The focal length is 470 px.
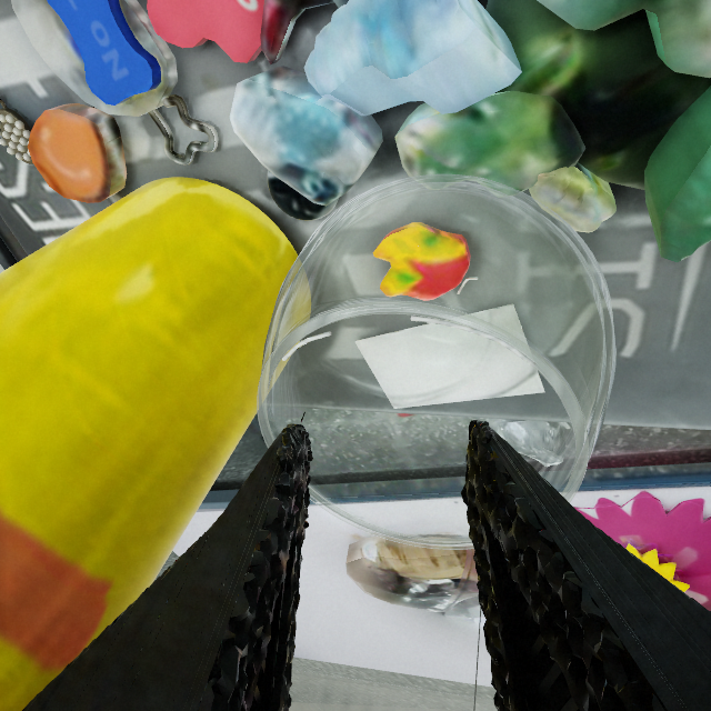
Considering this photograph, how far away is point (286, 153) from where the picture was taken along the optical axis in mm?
116

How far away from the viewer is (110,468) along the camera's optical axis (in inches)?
3.76

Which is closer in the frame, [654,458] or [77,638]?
[77,638]

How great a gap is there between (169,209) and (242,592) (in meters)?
0.12

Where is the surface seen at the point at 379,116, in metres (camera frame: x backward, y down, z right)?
(-0.136, -0.069, 0.007)

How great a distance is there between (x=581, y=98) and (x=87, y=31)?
0.432 ft

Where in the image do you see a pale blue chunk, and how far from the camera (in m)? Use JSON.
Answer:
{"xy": [310, 163], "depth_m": 0.118}

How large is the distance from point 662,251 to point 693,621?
0.257 feet

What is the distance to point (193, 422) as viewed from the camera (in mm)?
116

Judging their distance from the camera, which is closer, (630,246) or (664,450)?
(630,246)

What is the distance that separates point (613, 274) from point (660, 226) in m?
0.05

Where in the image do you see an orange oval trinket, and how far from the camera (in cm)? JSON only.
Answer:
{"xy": [91, 153], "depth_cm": 15.8}

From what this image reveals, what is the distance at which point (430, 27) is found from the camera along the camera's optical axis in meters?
0.09

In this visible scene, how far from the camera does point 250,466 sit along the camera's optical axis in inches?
37.64

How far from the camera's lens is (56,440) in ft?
0.29

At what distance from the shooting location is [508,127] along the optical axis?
0.10 meters

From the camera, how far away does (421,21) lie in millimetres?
85

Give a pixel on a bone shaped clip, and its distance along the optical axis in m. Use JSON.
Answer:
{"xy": [160, 121], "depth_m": 0.150}

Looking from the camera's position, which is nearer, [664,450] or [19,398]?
[19,398]

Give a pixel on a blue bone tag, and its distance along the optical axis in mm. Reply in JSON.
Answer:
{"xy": [119, 50], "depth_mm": 133}

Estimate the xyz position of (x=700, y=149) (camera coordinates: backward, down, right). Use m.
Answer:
(-0.087, -0.038, 0.063)
